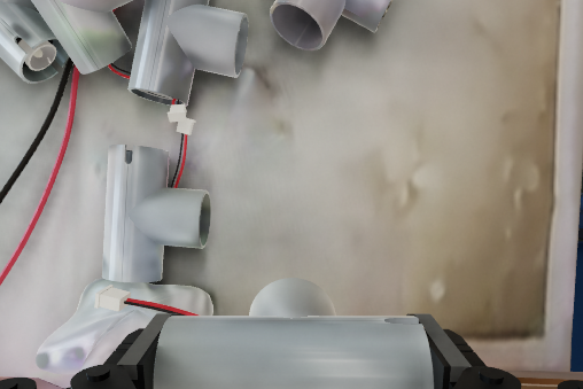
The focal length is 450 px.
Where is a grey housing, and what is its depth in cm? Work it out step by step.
Location: (187, 26)
Opposite edges: (139, 34), (245, 54)
Size in pixels = √((245 − 139)² + (54 − 34)²) = 108 px
Actual size ≈ 5.9 cm
Distance from the camera = focal length × actual size ÷ size in pixels = 450 × 5.9 ÷ 108 = 24.6 cm
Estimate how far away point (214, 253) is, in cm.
27.2
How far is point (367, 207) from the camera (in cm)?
26.7
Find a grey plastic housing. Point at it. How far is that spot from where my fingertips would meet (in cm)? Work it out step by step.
Where the fingertips would meet: at (292, 339), depth ≈ 14.9 cm
Grey plastic housing: at (364, 373), depth ≈ 11.7 cm
Ahead = object depth − fingertip depth = 11.7 − 14.9 = -3.2 cm
Right of the fingertips ≈ 1.8 cm
Down from the fingertips ≈ 0.2 cm
Straight-line distance = √(ahead² + right² + down²) = √((-3.2)² + 1.8² + 0.2²) = 3.7 cm
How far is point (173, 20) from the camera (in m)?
0.23
